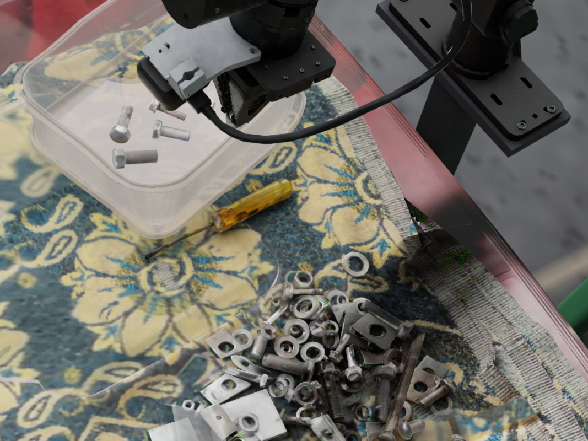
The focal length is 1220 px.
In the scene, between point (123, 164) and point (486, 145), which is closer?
point (123, 164)

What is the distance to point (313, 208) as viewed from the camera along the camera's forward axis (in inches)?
43.42

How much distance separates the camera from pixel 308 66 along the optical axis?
91.0 cm

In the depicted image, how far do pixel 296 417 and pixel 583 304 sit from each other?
3.265ft

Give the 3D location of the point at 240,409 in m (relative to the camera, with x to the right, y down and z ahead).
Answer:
(-0.043, 0.153, 0.989)

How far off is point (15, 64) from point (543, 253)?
113.9 centimetres

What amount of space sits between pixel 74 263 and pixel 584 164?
131.8 cm

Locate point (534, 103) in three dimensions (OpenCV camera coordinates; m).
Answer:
(0.233, -0.113, 1.186)

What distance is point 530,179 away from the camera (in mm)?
2119

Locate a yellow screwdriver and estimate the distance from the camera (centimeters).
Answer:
(276, 194), 109.0 centimeters

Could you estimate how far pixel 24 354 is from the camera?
3.260 feet

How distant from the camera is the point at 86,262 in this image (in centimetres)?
104.5

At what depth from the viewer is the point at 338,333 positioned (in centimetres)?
104.2

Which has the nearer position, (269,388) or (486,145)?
(269,388)

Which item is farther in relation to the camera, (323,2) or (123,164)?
(323,2)

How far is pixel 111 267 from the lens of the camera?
41.17 inches

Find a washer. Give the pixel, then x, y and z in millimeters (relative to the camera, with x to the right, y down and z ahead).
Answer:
(302, 324), at (7, 88, 1031)

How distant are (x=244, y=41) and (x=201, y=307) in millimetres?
253

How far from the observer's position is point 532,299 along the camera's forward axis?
110.3cm
